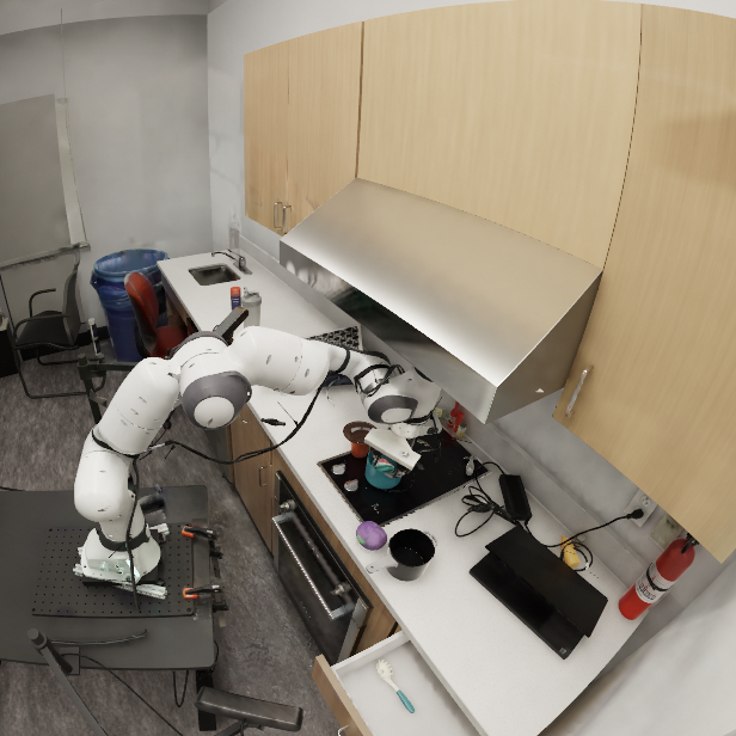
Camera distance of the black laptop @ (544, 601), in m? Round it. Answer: 1.0 metres
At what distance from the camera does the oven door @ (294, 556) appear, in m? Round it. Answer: 1.4 metres
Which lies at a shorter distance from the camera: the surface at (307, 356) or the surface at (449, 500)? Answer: the surface at (307, 356)
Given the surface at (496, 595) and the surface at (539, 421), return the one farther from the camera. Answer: the surface at (539, 421)
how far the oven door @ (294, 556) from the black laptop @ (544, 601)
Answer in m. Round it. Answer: 0.8 metres
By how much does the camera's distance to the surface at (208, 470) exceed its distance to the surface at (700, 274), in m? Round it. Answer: 1.8 metres
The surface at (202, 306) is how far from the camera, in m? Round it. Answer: 2.2 metres
